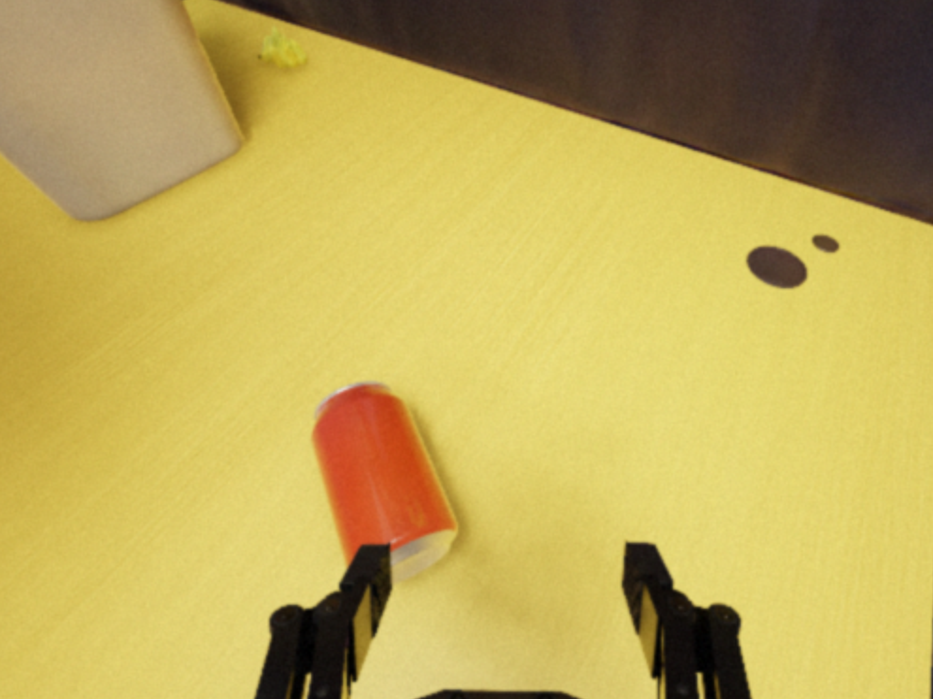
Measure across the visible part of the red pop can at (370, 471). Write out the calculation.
Actual size: about 12.5 cm
Edges: (336, 390), (414, 575)
Size in pixels = sqrt((414 - 336)^2 + (575 - 390)^2) = 201 px
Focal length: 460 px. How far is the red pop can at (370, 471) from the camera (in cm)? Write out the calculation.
Distance from the camera = focal length * actual size / size in pixels = 460 * 12.5 / 201 = 28.6 cm
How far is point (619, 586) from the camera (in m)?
0.287
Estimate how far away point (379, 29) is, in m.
0.682
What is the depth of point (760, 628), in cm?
27.6
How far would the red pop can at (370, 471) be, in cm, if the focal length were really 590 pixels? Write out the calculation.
Distance from the camera = focal length * actual size / size in pixels = 590 * 12.5 / 201 = 36.7 cm
